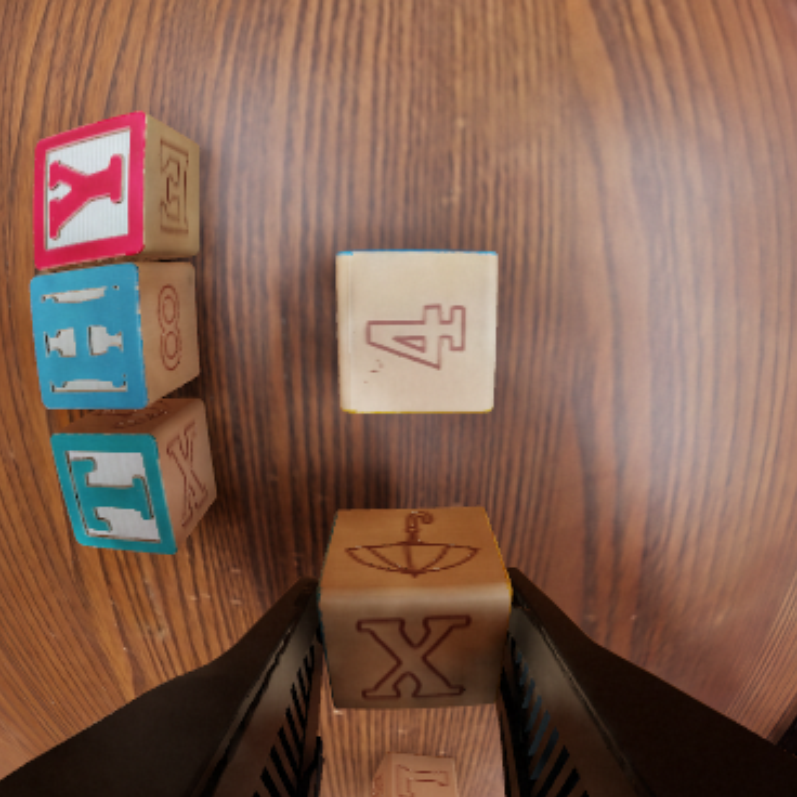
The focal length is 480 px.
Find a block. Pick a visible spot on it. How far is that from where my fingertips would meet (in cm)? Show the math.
Where the fingertips would meet: at (411, 596), depth ≈ 9.5 cm
Block: at (445, 332), depth ≈ 8.5 cm
Forward = object depth − fingertip depth = 8.5 − 9.5 = -1.0 cm
Right of the fingertips ≈ 0.6 cm
Down from the fingertips ≈ -5.3 cm
Total distance = √(forward² + right² + down²) = √((-1.0)² + 0.6² + (-5.3)²) = 5.4 cm
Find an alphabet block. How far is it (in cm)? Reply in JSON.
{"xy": [165, 447], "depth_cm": 9.6}
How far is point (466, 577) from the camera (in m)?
0.072
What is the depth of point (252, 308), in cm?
11.3
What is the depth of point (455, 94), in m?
0.098
